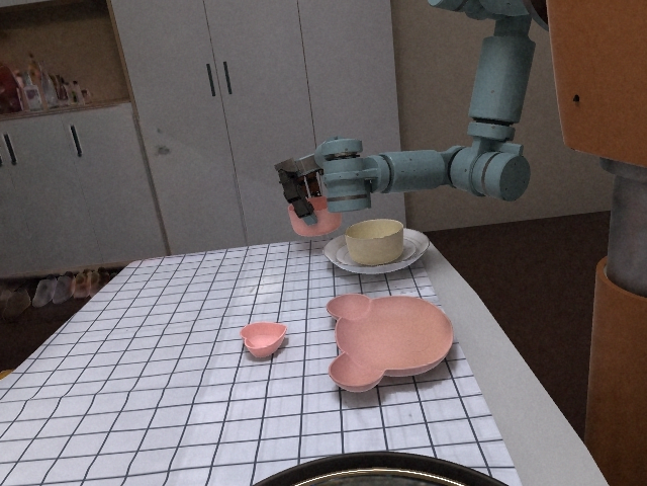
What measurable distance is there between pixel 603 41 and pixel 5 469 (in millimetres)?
755

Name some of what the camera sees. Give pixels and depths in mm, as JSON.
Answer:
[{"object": "large white plate", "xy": [330, 252], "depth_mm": 1019}, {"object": "beige bowl", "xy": [364, 244], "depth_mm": 942}, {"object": "pink bear-shaped plate", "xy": [398, 343], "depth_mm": 728}, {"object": "pink heart dish", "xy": [259, 341], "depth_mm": 782}]

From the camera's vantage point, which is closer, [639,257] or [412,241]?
[639,257]

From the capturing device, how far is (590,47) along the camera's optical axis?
494mm

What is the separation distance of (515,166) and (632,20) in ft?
1.282

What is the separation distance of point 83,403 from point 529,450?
544 mm

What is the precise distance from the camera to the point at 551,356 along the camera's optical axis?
185.6 centimetres

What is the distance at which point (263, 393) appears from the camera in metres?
0.671

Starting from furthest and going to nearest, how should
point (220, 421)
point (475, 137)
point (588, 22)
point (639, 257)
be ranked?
point (475, 137), point (220, 421), point (639, 257), point (588, 22)

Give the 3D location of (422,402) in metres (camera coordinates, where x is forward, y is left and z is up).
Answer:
(0.618, -0.114, -0.185)

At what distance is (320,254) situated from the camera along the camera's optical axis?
1082mm

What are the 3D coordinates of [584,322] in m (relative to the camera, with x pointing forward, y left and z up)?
(2.031, -0.996, -0.302)

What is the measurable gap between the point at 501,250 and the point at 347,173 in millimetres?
2153

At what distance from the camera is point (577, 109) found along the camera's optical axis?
1.739 ft

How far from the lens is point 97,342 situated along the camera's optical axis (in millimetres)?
846

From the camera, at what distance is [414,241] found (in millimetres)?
1031

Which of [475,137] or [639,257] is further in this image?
[475,137]

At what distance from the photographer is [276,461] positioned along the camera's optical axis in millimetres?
556
